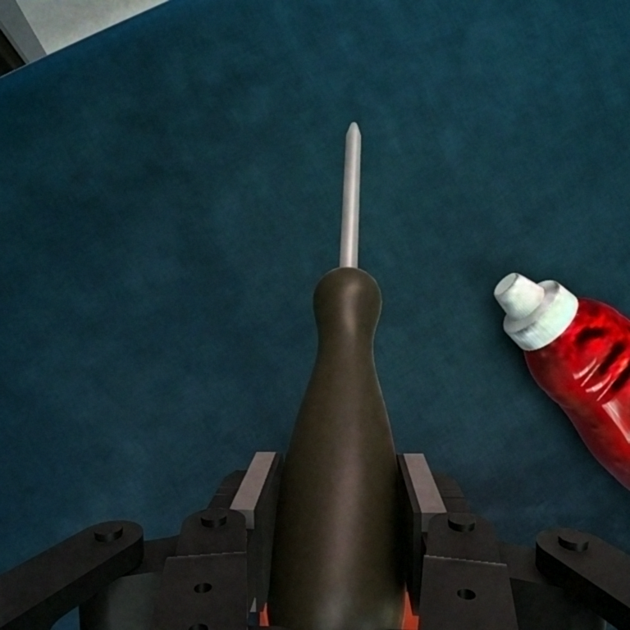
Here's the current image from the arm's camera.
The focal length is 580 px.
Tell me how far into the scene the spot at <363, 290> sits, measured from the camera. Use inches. roughly 6.7 inches
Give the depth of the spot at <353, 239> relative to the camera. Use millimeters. roughly 191 millimeters
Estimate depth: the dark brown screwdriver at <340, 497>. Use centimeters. roughly 12.9 centimeters
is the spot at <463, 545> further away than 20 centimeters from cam no
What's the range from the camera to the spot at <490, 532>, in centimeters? roughly 10.5 centimeters
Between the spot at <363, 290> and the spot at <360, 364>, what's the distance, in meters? roughly 0.025 meters
